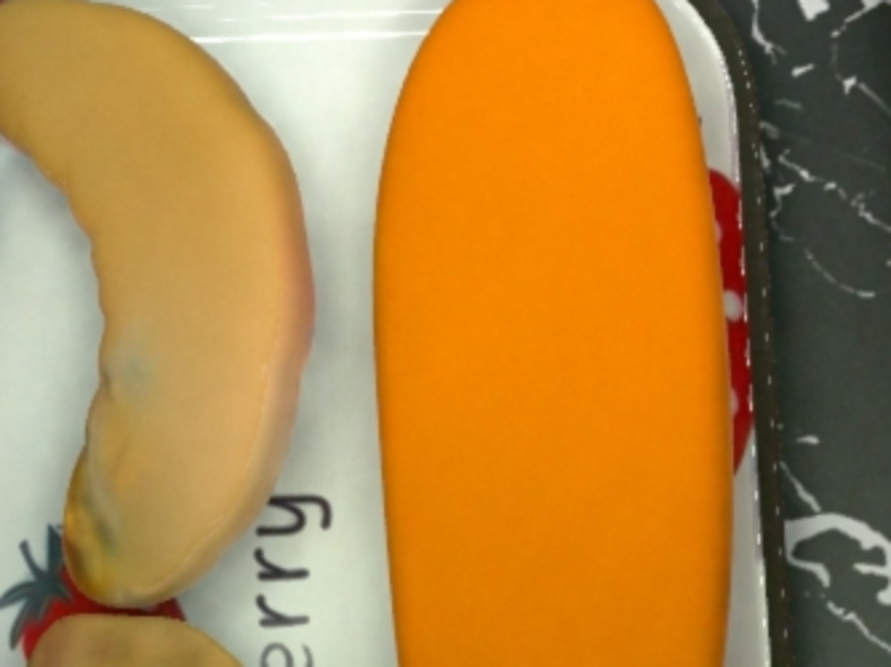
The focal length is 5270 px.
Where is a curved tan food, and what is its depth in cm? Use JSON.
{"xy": [214, 324], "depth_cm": 107.4}
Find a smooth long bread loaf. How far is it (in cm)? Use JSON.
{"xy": [510, 540], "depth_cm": 106.1}
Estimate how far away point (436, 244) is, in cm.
107.9
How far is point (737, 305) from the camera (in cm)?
110.8
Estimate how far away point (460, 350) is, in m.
1.07
